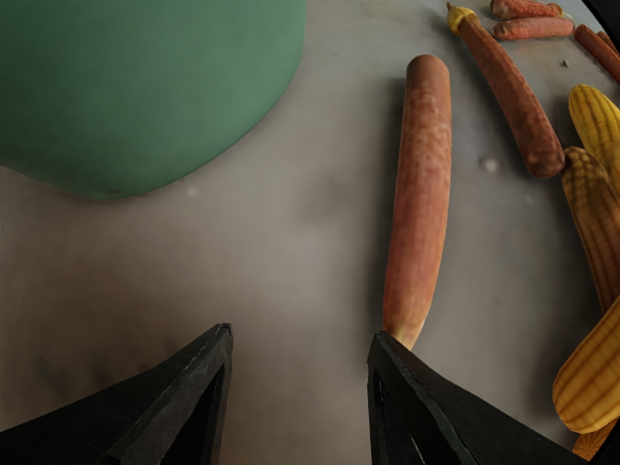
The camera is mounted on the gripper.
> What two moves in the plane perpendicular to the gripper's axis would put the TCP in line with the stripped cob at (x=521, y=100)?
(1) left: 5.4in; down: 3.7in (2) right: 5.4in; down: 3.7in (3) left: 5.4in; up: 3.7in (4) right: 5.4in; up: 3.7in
4
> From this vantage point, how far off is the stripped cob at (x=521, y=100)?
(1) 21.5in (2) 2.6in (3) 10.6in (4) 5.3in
4
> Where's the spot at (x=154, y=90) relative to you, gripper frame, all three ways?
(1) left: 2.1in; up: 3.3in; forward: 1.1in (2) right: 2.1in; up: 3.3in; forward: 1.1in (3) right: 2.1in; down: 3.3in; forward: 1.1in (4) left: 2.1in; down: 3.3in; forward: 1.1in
1
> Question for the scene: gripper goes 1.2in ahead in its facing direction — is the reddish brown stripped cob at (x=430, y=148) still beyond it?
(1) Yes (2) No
1
